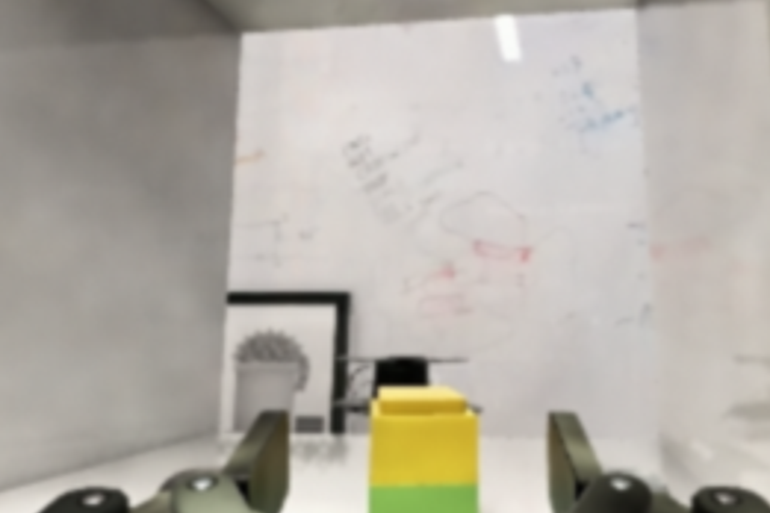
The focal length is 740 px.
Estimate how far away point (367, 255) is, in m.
1.337
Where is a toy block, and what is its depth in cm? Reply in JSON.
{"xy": [426, 423], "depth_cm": 21.9}
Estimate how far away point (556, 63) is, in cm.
136.0
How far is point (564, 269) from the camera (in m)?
1.283
